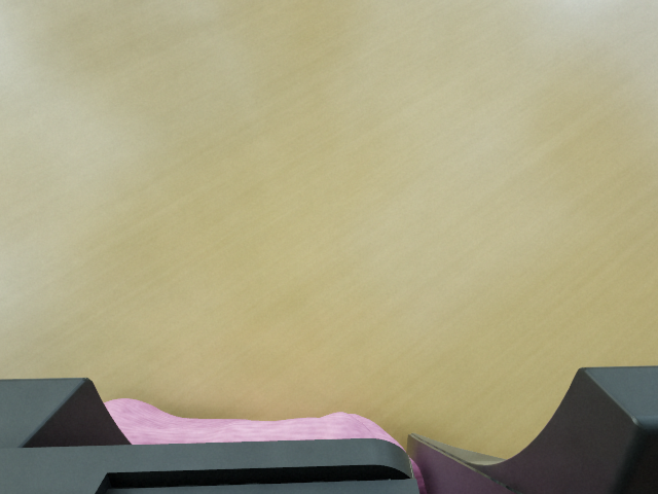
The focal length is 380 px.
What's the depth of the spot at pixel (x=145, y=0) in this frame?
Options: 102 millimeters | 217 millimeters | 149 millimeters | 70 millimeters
217 millimeters

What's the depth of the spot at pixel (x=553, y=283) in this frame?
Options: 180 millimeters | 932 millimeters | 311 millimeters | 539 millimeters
180 millimeters

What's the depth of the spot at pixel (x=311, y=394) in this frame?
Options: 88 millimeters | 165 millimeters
165 millimeters

